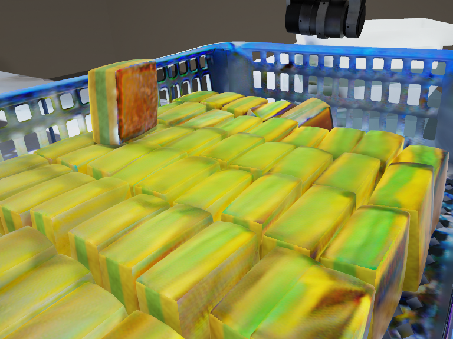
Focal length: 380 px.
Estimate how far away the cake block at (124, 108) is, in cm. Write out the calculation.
Actual size ≈ 8.1 cm
Edge pixels: (121, 61), (127, 141)
Size in pixels = sqrt((127 - 121)^2 + (141 - 61)^2) = 80 px
Distance from the camera = focal length * actual size / size in pixels = 380 * 8.1 / 80 = 38.5 cm
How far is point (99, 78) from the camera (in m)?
0.364
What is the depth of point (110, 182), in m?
0.316
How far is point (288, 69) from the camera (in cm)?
60.0
